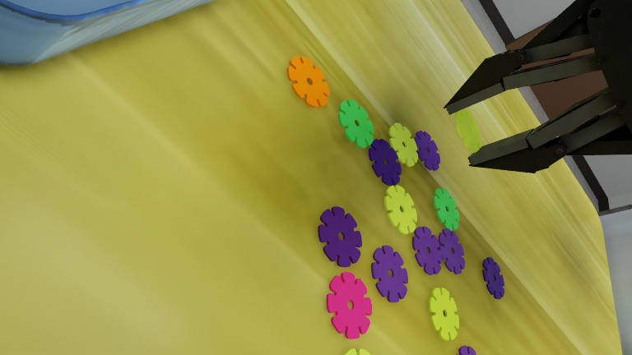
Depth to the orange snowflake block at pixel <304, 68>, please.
10.2 inches

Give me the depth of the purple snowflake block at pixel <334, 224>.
9.2 inches

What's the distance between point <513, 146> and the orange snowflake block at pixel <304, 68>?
5.4 inches

